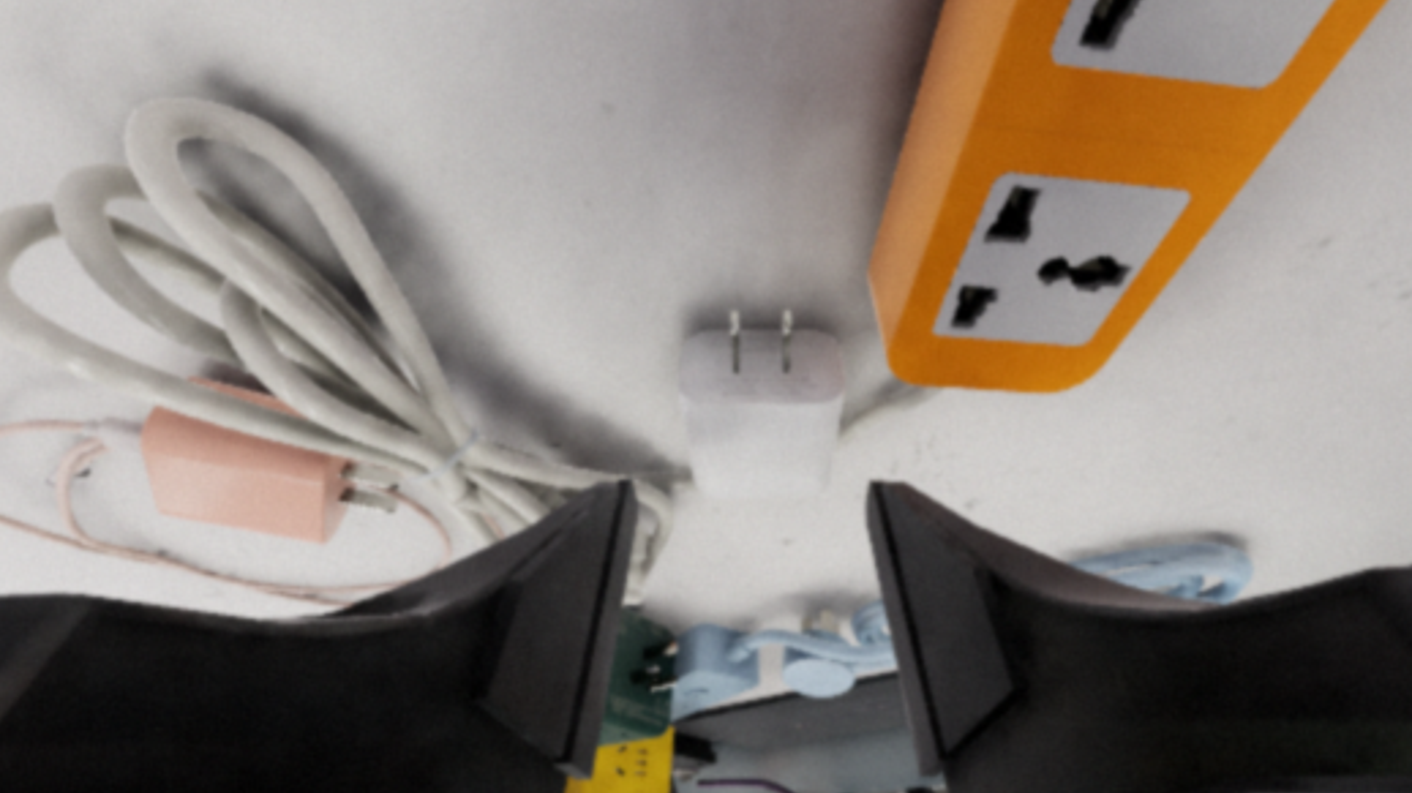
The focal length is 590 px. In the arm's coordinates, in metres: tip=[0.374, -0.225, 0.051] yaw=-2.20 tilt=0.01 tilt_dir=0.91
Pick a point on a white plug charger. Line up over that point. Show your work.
White plug charger: pixel (748, 442)
Where the gripper would land: (750, 428)
Offset right in the image ≈ -0.001 m
Offset up in the image ≈ -0.006 m
Image right, in the arm's axes = (cos(yaw), sin(yaw)) = (cos(-2.20), sin(-2.20)) = (-0.589, -0.808)
Image up, in the arm's axes = (-sin(yaw), cos(yaw)) = (0.808, -0.589)
Move = offset right * image right + offset up * image up = -0.001 * (-0.589, -0.808) + (-0.006) * (0.808, -0.589) = (-0.004, 0.004) m
Target = tip + move = (0.374, -0.225) + (-0.004, 0.004) = (0.370, -0.221) m
Length of the move = sqrt((-0.004)^2 + 0.004^2) = 0.006 m
Already lined up (within 0.02 m)? 0.006 < 0.02, so yes
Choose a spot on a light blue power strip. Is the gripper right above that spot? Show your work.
Light blue power strip: pixel (720, 669)
Where the gripper would land: (750, 428)
Offset right in the image ≈ -0.019 m
Offset up in the image ≈ -0.203 m
Image right, in the arm's axes = (cos(yaw), sin(yaw)) = (cos(-2.20), sin(-2.20)) = (-0.589, -0.808)
Image up, in the arm's axes = (-sin(yaw), cos(yaw)) = (0.808, -0.589)
Move = offset right * image right + offset up * image up = -0.019 * (-0.589, -0.808) + (-0.203) * (0.808, -0.589) = (-0.153, 0.135) m
Target = tip + move = (0.374, -0.225) + (-0.153, 0.135) = (0.221, -0.090) m
Length of the move = sqrt((-0.153)^2 + 0.135^2) = 0.204 m
Lined up (within 0.02 m)? 0.204 >= 0.02, so no
